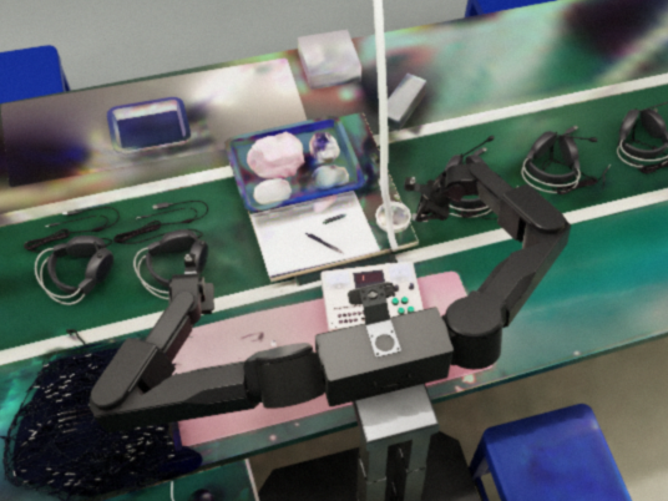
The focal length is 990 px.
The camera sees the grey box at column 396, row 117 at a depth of 2.9 metres.
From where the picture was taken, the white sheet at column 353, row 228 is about 2.7 metres away.
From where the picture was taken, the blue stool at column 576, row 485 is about 2.6 metres away.
